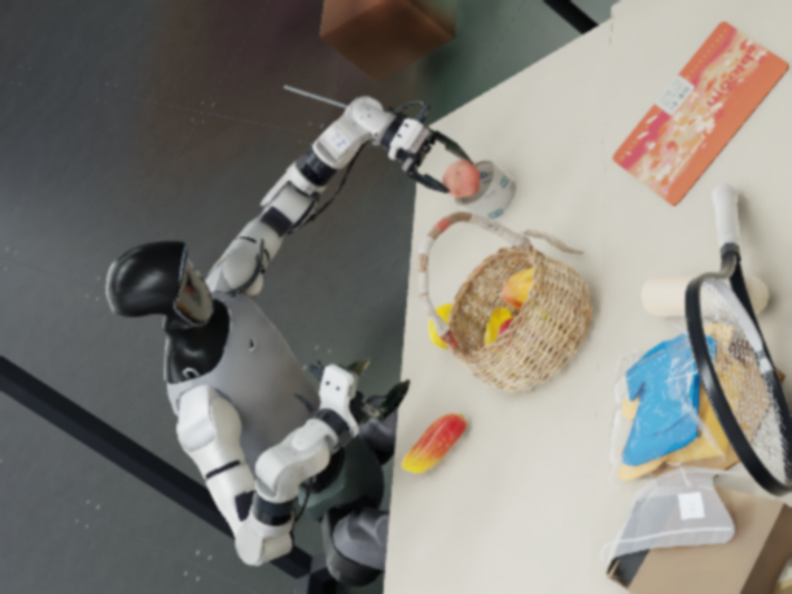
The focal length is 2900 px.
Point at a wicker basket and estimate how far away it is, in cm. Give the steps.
Position in the image: (560, 303)
Endpoints: (417, 283), (589, 328)
Size in the image = sqrt((589 - 417)**2 + (328 - 283)**2) = 178 px
Actual size ~ 26.3 cm
Depth = focal length * actual size / size in the image = 2900 * 26.3 / 178 = 428.5 cm
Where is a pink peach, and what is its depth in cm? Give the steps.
Position in the image: (461, 174)
Endpoints: (442, 178), (481, 178)
Size in the image = 481 - 442 = 39 px
Actual size ~ 6.0 cm
Depth = focal length * actual size / size in the image = 2900 * 6.0 / 39 = 446.2 cm
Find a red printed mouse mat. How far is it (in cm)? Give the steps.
Position in the image: (706, 98)
Endpoints: (642, 183), (757, 41)
Size in the image = sqrt((757 - 642)**2 + (183 - 41)**2) = 183 px
Actual size ~ 26.8 cm
Depth = focal length * actual size / size in the image = 2900 * 26.8 / 183 = 424.7 cm
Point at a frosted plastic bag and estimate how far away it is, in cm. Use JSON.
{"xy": [650, 523], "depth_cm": 384.0}
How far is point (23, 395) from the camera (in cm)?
519.0
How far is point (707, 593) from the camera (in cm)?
368.7
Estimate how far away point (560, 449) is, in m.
4.119
